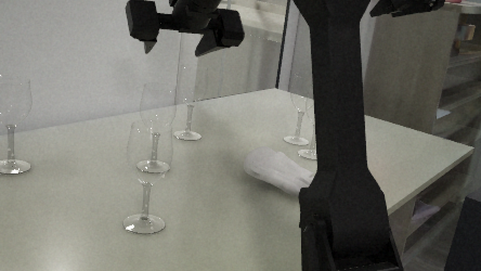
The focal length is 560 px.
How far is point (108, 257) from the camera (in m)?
0.66
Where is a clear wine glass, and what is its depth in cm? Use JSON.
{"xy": [160, 100], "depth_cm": 86.2}
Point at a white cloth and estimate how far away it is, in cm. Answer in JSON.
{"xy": [285, 169], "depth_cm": 92.3}
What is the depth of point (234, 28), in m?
0.91
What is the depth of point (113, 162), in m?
0.93
